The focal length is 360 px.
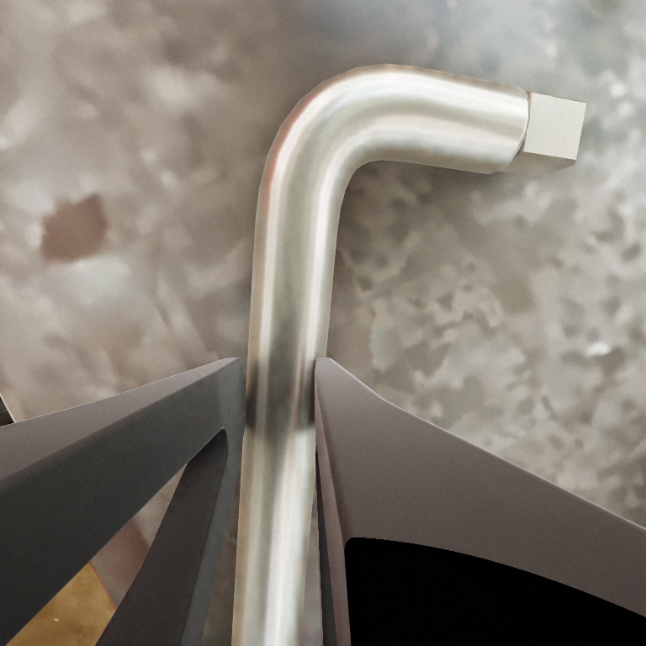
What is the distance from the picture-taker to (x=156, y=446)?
1.46 inches

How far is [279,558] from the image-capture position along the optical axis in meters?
0.08

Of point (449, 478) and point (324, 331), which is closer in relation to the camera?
point (449, 478)

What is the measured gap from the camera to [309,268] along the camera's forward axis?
67 mm

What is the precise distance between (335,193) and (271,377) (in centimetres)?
3.7

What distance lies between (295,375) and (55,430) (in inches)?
1.74

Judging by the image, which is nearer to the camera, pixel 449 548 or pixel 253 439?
pixel 449 548

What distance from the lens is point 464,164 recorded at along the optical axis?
7.4 cm

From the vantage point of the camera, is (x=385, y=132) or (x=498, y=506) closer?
(x=498, y=506)

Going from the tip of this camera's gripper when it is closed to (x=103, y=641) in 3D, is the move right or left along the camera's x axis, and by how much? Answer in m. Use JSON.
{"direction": "left", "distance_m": 0.018}

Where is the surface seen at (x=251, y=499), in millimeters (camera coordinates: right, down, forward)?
(-15, 37, 75)

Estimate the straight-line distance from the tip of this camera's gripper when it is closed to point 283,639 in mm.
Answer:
58

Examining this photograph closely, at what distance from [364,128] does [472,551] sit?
2.64 inches

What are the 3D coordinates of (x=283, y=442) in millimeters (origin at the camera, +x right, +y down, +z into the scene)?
(-8, 24, 72)

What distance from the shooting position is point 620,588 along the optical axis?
13mm

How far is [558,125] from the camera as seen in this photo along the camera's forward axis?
72 mm

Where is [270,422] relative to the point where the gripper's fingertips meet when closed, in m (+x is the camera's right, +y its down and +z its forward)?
(-0.002, 0.007, -0.003)

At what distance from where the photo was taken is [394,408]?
35 millimetres

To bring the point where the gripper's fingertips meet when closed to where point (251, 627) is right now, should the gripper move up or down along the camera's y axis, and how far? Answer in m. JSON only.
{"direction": "down", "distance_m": 0.054}

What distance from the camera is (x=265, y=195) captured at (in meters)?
0.07

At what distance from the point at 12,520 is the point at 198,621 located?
4.1cm

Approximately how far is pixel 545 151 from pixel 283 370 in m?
0.07

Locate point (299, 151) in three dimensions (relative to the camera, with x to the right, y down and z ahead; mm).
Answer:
(-4, -30, 63)

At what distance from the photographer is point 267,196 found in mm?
66
